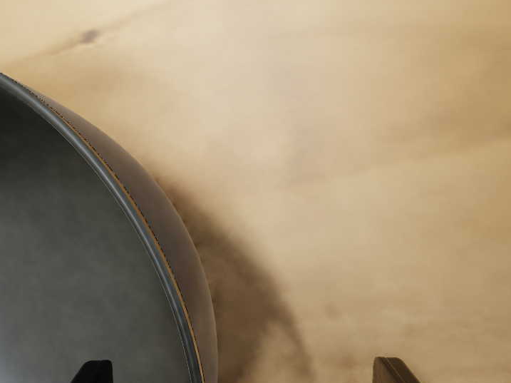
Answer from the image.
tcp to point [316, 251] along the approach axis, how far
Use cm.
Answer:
Only counting the approach direction, point [316, 251] is forward of the fingertip plane by 3.3 cm.
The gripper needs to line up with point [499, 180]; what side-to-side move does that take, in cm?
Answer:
Relative to the jaws, the side-to-side position of point [499, 180] is 7.9 cm to the right.
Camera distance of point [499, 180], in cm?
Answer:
Seen from the camera, point [499, 180] lies at a depth of 11.4 cm.
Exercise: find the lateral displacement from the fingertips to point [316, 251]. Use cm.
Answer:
Compared with the fingertips, point [316, 251] sits off to the side by 2.7 cm to the right.
